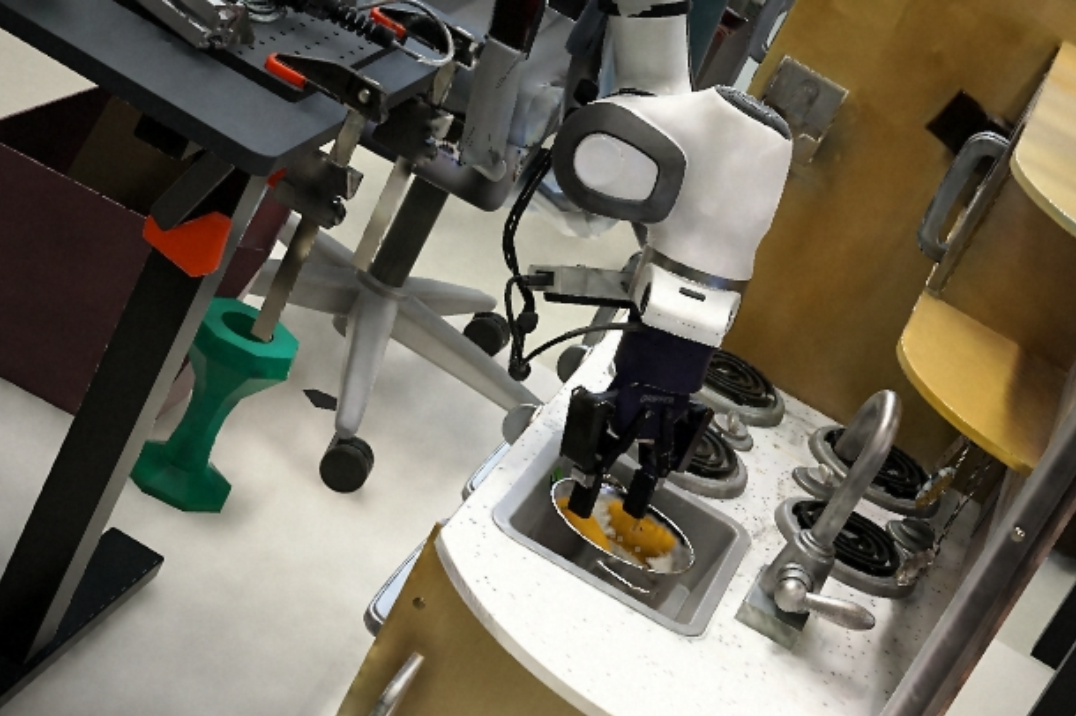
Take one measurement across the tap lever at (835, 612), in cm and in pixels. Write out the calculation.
True size ≈ 8.2 cm
Edge pixels: (774, 582), (869, 629)
Size in pixels = sqrt((869 - 774)^2 + (629 - 582)^2) = 106 px
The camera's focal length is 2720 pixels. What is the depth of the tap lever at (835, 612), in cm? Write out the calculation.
Distance = focal length * true size / size in pixels = 2720 * 8.2 / 106 = 210.4 cm
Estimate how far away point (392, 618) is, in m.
2.092
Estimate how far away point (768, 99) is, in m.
2.519
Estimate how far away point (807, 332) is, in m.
2.582
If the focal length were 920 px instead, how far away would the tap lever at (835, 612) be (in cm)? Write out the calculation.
Distance = focal length * true size / size in pixels = 920 * 8.2 / 106 = 71.2 cm
